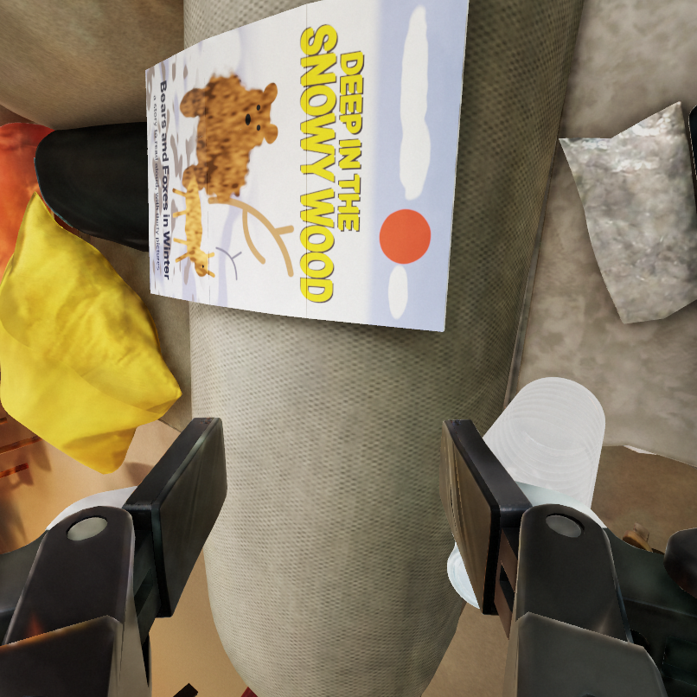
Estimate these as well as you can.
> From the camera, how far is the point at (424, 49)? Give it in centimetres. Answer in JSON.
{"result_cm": 19.0}
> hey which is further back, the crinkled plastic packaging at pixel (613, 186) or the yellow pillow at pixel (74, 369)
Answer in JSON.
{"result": "yellow pillow"}
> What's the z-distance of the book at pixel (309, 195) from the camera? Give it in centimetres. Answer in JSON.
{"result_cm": 22.8}
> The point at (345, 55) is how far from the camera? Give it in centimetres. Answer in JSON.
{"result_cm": 20.5}
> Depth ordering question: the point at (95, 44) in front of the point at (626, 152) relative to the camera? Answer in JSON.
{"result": false}
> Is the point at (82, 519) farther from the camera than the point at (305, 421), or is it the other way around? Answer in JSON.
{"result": "point at (305, 421)"}
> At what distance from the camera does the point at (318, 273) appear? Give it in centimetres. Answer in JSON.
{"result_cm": 23.5}
